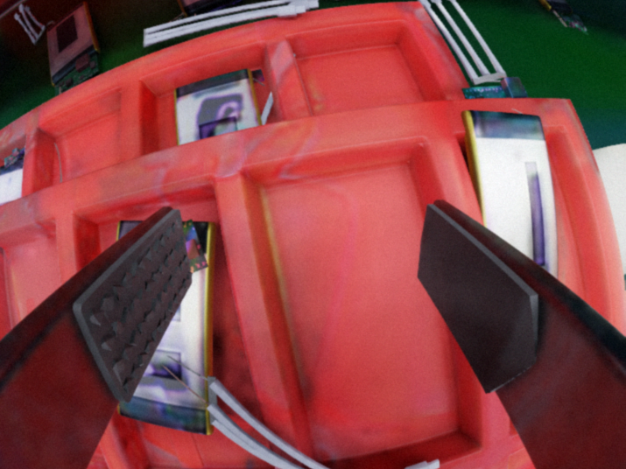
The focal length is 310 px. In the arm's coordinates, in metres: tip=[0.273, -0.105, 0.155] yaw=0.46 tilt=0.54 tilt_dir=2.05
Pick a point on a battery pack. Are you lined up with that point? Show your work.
Battery pack: at (66, 63)
Going straight down, the gripper lands at: (305, 258)
Error right in the picture ≈ -0.215 m
Error up in the picture ≈ 0.180 m
Picture right, in the arm's axes = (cos(yaw), sin(yaw)) = (cos(0.46), sin(0.46)) = (0.896, 0.444)
Picture up, in the arm's axes = (-sin(yaw), cos(yaw)) = (-0.444, 0.896)
Move = error right × picture right + error up × picture up = -0.215 × (0.896, 0.444) + 0.180 × (-0.444, 0.896) = (-0.273, 0.066) m
Goal = tip + move = (0.273, -0.105) + (-0.273, 0.066) = (0.000, -0.039) m
Distance to move = √((-0.273)² + 0.066²) = 0.281 m
Lined up (within 0.02 m)? 0.281 ≥ 0.02, so no
